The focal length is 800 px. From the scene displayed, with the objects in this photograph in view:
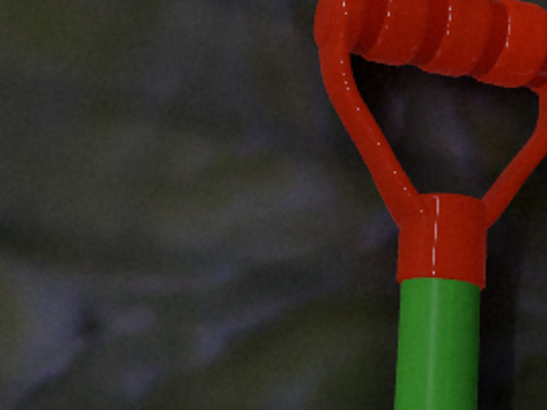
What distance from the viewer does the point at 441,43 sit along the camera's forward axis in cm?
22.3

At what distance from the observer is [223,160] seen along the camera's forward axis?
22.2cm

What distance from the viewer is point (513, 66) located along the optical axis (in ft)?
0.751

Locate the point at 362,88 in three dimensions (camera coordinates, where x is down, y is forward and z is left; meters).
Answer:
(-0.034, 0.238, -0.025)

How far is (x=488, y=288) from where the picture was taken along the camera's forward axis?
9.29 inches

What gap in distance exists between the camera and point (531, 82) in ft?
0.776

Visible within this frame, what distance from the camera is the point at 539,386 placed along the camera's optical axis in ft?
0.768

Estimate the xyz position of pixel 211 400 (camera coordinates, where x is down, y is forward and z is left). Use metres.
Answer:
(0.050, 0.208, 0.016)

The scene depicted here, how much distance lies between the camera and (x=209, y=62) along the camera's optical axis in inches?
8.93

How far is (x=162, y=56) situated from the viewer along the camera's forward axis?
0.223 metres

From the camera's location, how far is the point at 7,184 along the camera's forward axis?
0.669ft

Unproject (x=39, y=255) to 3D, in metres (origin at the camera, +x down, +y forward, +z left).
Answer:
(0.013, 0.203, 0.061)
